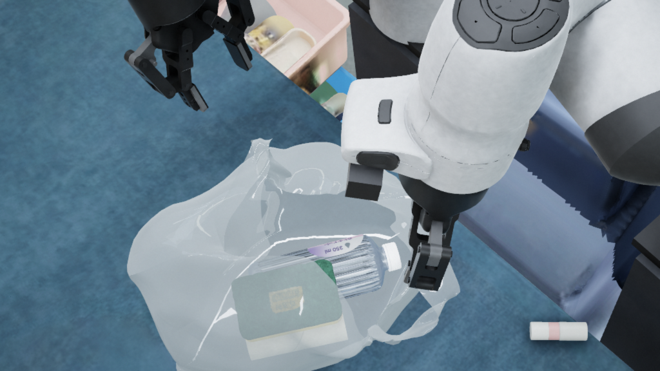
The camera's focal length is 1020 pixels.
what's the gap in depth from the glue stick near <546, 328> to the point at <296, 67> about 55.1 cm
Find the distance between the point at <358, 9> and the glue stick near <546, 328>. about 50.4 cm
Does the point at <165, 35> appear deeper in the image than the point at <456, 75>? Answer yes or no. yes
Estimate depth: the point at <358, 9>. about 135.0 cm
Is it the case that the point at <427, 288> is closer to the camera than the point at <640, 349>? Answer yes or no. yes
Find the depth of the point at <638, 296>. about 120.7 cm
